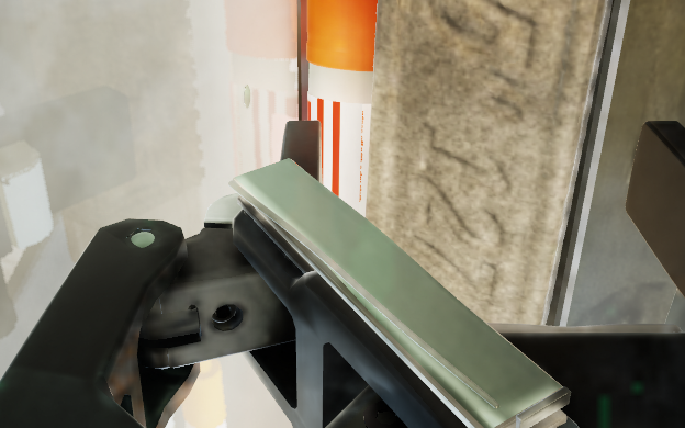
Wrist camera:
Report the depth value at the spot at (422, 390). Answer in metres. about 0.080 metres
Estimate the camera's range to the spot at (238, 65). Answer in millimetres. about 177 millimetres
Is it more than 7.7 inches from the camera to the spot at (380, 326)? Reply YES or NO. NO
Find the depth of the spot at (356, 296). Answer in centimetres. about 9.0 centimetres
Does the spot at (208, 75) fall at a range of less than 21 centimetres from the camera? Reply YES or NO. YES
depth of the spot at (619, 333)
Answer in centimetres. about 10.0 centimetres
